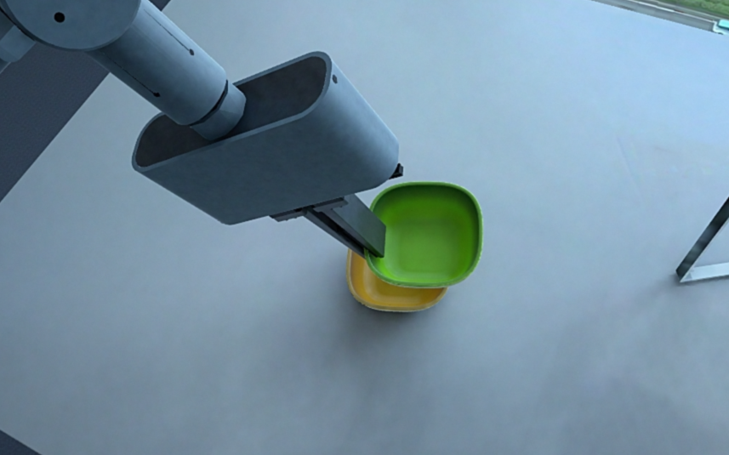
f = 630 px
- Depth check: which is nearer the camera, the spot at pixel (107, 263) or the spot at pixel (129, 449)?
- the spot at pixel (129, 449)
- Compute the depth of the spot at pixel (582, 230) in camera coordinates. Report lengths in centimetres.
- 60.7 cm
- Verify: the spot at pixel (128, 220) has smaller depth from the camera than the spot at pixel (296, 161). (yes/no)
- no
